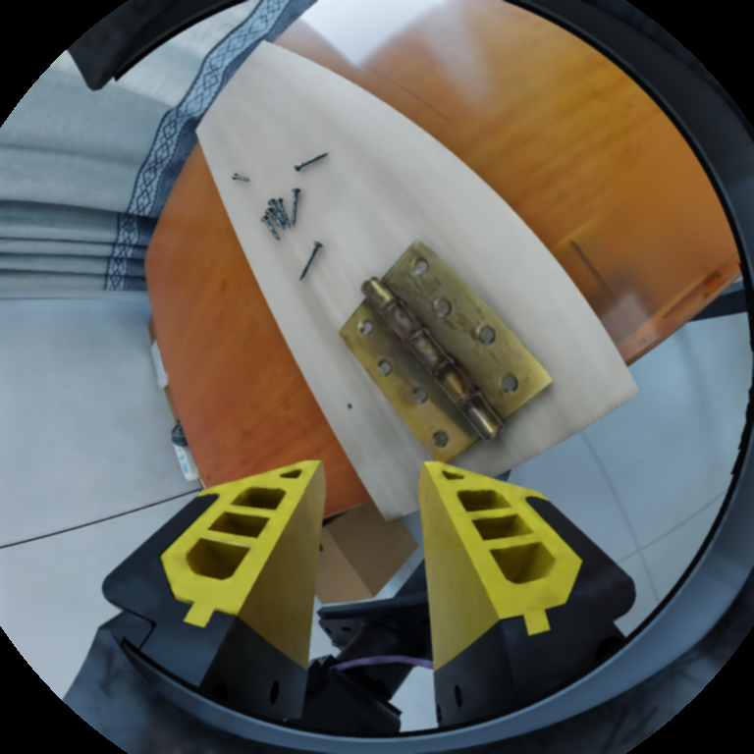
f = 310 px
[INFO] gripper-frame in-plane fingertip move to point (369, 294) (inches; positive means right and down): (-0.1, -1.3)
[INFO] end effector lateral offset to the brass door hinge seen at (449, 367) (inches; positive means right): 1.4
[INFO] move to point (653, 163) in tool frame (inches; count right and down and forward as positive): (6.7, -5.4, 3.4)
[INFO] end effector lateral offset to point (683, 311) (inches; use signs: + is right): 6.9
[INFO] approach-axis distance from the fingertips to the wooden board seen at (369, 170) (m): 0.143
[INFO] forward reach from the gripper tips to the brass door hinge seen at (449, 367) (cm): 6.4
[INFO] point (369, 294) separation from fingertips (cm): 10.3
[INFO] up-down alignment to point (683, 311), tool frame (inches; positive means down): -2.0
